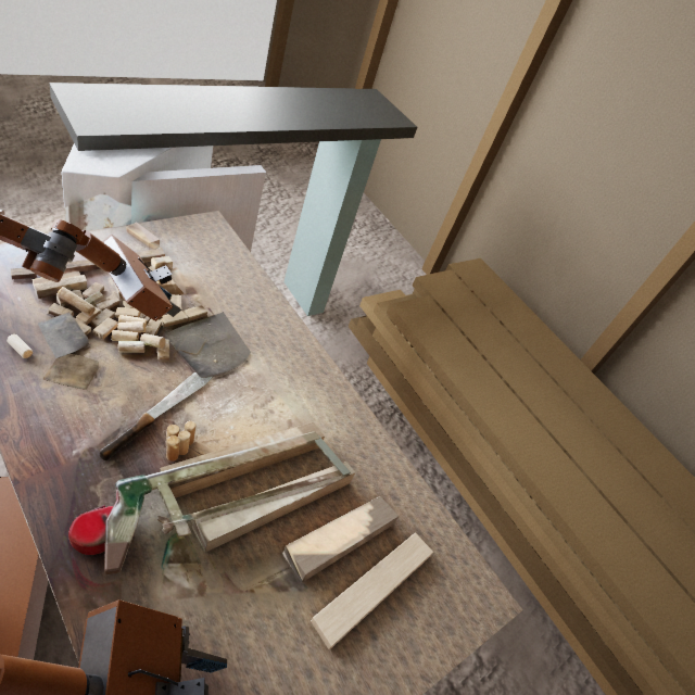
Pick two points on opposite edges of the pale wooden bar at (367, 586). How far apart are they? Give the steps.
Real size ≈ 4.9 cm
Edges: (360, 578), (381, 601)
Apparent size = √((381 - 360)² + (601 - 578)²) = 31 px
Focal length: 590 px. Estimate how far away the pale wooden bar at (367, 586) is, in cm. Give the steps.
Depth = focal length × real size / apparent size = 590 × 4.9 / 31 = 93.3 cm
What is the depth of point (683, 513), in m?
1.833
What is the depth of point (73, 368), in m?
1.102
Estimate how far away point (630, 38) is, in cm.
191.2
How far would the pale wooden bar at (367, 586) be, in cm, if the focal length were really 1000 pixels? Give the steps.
Depth = focal length × real size / apparent size = 1000 × 4.9 / 31 = 158.1 cm
